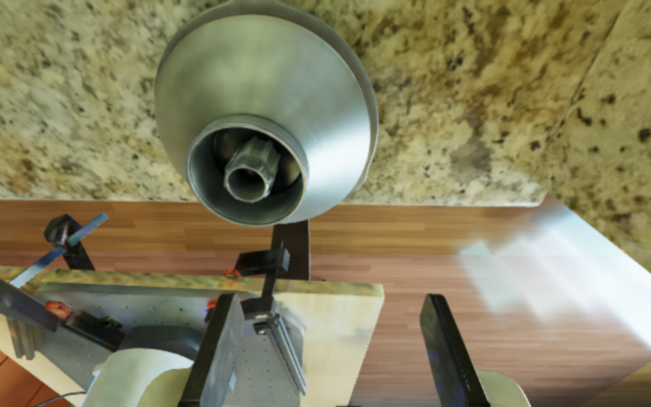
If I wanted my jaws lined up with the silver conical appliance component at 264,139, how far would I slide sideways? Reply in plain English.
0.034 m to the left to line up with the silver conical appliance component.
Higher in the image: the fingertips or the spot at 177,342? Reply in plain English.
In the image, the fingertips appear higher than the spot at 177,342.
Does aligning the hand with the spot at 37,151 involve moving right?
no
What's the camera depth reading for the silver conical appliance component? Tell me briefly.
Roughly 0.137 m from the viewpoint.
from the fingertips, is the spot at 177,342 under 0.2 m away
no
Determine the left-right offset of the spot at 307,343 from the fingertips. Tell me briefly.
Roughly 0.035 m to the left for the spot at 307,343.
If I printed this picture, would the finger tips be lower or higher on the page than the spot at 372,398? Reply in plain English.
The finger tips are higher in the picture.
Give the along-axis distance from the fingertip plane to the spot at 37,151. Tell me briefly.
Approximately 0.116 m.
